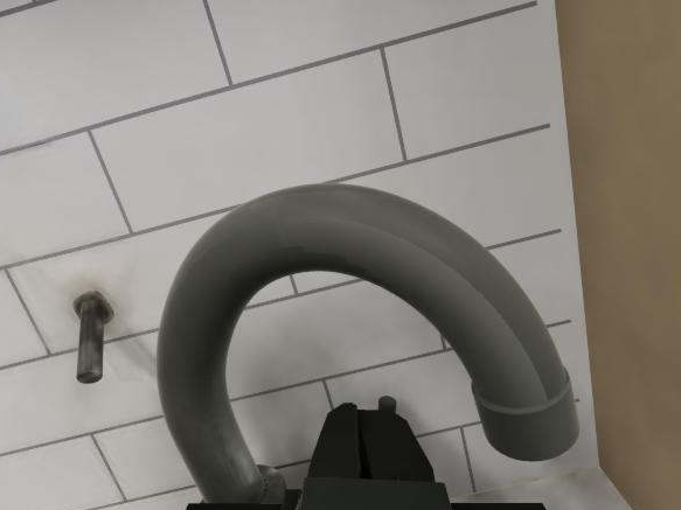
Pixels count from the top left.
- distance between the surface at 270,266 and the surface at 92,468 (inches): 6.0
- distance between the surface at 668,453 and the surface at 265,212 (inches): 5.6
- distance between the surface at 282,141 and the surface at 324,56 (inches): 1.2
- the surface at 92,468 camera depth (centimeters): 18.8
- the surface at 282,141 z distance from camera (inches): 5.9
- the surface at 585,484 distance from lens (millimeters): 185
